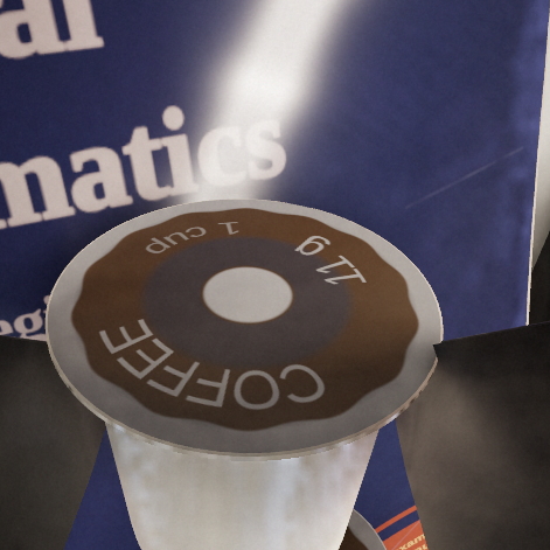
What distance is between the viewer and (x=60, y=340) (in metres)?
0.077

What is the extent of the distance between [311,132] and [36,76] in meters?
0.048

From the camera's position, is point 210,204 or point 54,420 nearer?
point 54,420

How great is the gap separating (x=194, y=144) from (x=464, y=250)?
6.5 centimetres

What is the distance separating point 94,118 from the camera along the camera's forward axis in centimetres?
10.7

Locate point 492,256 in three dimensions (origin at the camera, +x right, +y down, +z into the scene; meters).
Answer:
(0.048, -0.004, 0.146)

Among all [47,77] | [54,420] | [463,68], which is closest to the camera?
[54,420]

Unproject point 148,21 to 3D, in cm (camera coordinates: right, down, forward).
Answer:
(-2.0, -4.1, 10.5)

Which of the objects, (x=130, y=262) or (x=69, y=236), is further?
(x=69, y=236)

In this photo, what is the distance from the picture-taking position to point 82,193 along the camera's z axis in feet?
0.363

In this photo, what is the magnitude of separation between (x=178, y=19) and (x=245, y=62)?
1.3 cm

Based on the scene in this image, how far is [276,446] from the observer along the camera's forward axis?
2.62 inches

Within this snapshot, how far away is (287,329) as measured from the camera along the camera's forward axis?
80mm

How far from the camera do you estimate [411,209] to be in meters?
0.134

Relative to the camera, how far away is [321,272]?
90 mm

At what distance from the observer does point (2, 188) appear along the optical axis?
0.106 metres

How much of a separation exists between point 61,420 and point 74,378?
0.014m

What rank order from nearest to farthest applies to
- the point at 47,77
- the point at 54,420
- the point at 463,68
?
the point at 54,420, the point at 47,77, the point at 463,68

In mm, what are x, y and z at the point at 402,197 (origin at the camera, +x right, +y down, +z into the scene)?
(26, -16, 132)

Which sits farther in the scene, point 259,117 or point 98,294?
point 259,117

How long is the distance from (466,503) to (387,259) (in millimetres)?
36

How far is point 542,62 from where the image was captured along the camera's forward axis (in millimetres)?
132
